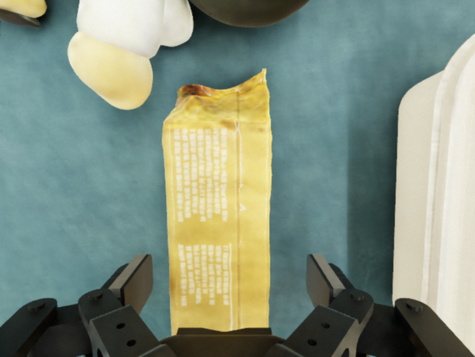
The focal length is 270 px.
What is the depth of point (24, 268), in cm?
18.8
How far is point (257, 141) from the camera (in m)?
0.122
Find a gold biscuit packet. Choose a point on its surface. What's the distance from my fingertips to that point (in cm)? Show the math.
Where the fingertips would meet: pixel (230, 265), depth ≈ 15.8 cm
Gold biscuit packet: pixel (223, 229), depth ≈ 12.9 cm
Ahead = object depth − fingertip depth = 12.9 − 15.8 = -2.9 cm
Right of the fingertips ≈ -0.2 cm
Down from the fingertips ≈ -2.6 cm
Distance = √(ahead² + right² + down²) = √((-2.9)² + (-0.2)² + (-2.6)²) = 3.9 cm
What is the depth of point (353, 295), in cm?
10.4
